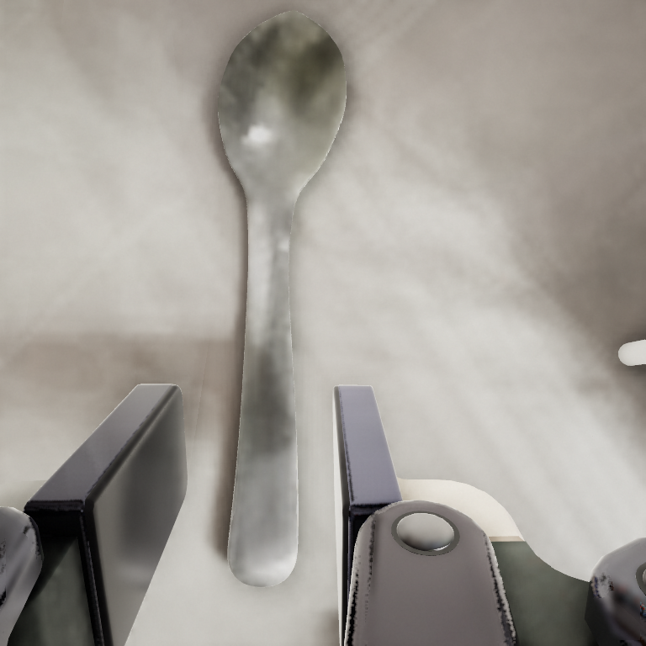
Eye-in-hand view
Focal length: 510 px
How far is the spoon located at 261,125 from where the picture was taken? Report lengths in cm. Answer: 12.1 centimetres
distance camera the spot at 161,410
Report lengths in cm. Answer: 7.7 centimetres
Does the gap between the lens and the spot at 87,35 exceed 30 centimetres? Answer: no
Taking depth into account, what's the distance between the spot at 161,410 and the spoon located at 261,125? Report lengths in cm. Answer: 7.5 centimetres
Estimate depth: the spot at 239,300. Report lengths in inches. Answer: 4.7 inches
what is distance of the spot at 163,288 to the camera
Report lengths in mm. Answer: 120 millimetres
